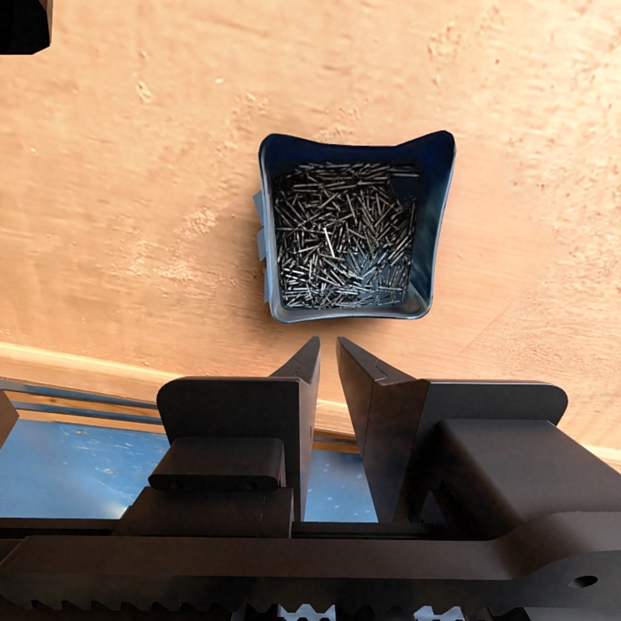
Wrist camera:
Depth-wise, the wooden strip located at [141, 424] or the blue nail tray located at [433, 156]: which comes first?
Answer:
the blue nail tray
quick q: the point at [415, 450] under 7 centimetres from the cam?
Answer:
yes
How much farther from the camera is the point at [75, 388] than the point at [263, 238]?
Answer:
7.0 centimetres
depth from camera for the point at [360, 259]
Answer:
14.1 centimetres
the depth at the point at [432, 455]?
Answer:
3.9 centimetres
Is the point at [155, 559] or is the point at [403, 270] the farther one from the camera?
Answer:
the point at [403, 270]
Between the point at [432, 455] and the blue nail tray located at [433, 156], what's the distance?
Answer:
15.0 centimetres
